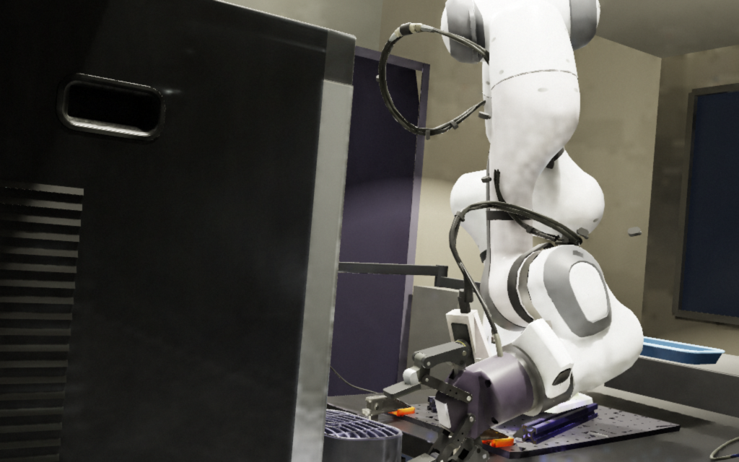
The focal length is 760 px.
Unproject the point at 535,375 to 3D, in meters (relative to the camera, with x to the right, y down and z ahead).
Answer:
(0.189, 0.165, 0.870)

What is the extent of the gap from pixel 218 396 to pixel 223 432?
3.1 centimetres

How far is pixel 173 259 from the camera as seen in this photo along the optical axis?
59.8 cm

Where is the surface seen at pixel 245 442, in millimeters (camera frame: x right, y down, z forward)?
(-103, 176, 636)

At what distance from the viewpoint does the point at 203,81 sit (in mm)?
608

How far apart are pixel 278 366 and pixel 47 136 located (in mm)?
260

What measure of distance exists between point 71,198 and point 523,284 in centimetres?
56.1

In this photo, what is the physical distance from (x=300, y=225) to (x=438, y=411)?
32.3 centimetres

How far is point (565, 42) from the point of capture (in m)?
0.955

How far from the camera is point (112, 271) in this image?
0.573 meters

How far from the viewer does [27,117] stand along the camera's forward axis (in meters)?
0.538

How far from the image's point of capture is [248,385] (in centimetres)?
63.6

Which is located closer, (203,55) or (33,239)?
(33,239)

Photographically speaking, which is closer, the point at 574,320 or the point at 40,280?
the point at 40,280

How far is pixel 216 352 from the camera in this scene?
0.620m

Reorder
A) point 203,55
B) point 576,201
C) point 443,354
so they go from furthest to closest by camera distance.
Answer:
point 576,201
point 443,354
point 203,55

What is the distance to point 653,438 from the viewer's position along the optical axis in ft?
4.224
